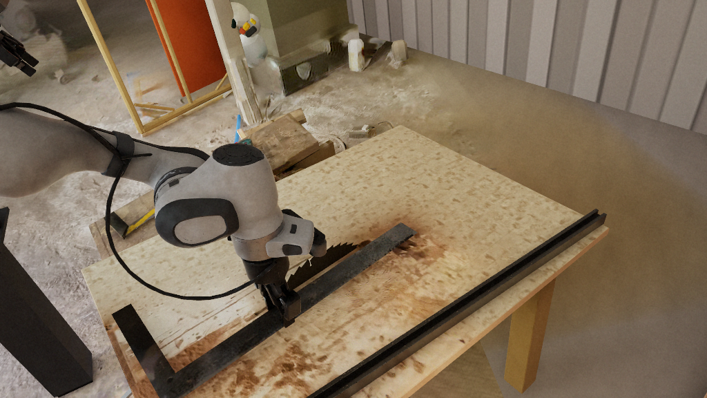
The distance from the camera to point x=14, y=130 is fifty-three centimetres.
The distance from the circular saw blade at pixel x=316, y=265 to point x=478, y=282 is thirty-five centimetres.
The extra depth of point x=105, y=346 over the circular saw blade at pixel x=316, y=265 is eighty centimetres.
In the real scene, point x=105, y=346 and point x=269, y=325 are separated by one hundred thirty centimetres, point to point.
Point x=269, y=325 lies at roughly eighty-six centimetres from the camera.
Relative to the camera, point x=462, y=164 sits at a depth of one hundred thirty-four centimetres.
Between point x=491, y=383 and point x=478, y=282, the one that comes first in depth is point x=478, y=282.
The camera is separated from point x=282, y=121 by one hundred seventy-three centimetres.
